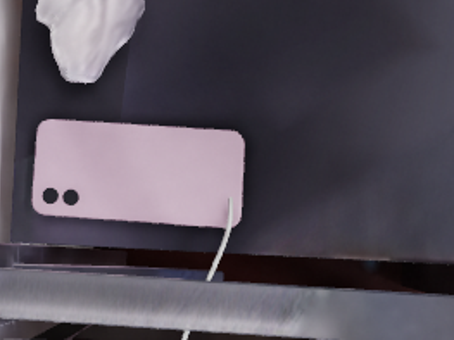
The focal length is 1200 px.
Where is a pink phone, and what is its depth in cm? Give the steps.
Position in the image: (102, 187)
Opposite edges: (34, 167), (243, 180)
Size in pixels = sqrt((243 - 34)^2 + (180 - 167)^2) = 209 px
Actual size: about 15.1 cm
Distance = focal length * actual size / size in pixels = 1200 * 15.1 / 209 = 86.7 cm
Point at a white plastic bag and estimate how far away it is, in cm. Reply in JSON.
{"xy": [80, 0], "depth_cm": 84.6}
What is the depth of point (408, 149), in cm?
86.1
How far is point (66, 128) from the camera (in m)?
0.881
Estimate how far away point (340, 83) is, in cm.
87.4
